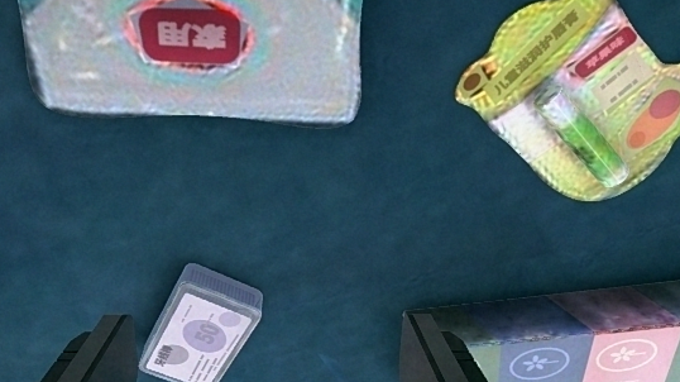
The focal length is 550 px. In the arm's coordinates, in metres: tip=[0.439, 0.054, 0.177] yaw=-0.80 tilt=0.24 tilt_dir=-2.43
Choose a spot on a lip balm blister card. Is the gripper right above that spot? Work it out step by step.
Lip balm blister card: at (579, 39)
Spot straight below the gripper: (281, 122)
Gap right in the image: about 0.151 m
Gap up in the image: about 0.043 m
Image right, in the arm's axes = (cos(yaw), sin(yaw)) = (cos(-0.80), sin(-0.80)) = (0.697, -0.717)
Image up, in the arm's axes = (-sin(yaw), cos(yaw)) = (0.717, 0.697)
Move = gap right * image right + gap up * image up = 0.151 * (0.697, -0.717) + 0.043 * (0.717, 0.697) = (0.136, -0.078) m
Goal = tip + move = (0.439, 0.054) + (0.136, -0.078) = (0.575, -0.024) m
Length of the move = sqrt(0.136^2 + (-0.078)^2) = 0.157 m
Lined up (within 0.02 m)? 0.157 >= 0.02, so no
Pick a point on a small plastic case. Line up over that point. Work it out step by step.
Small plastic case: at (226, 314)
Spot straight below the gripper: (281, 122)
Gap right in the image: about -0.036 m
Gap up in the image: about -0.125 m
Image right, in the arm's axes = (cos(yaw), sin(yaw)) = (cos(-0.80), sin(-0.80)) = (0.697, -0.717)
Image up, in the arm's axes = (-sin(yaw), cos(yaw)) = (0.717, 0.697)
Move = gap right * image right + gap up * image up = -0.036 * (0.697, -0.717) + (-0.125) * (0.717, 0.697) = (-0.115, -0.061) m
Goal = tip + move = (0.439, 0.054) + (-0.115, -0.061) = (0.324, -0.007) m
Length of the move = sqrt((-0.115)^2 + (-0.061)^2) = 0.130 m
Already lined up (within 0.02 m)? 0.130 >= 0.02, so no
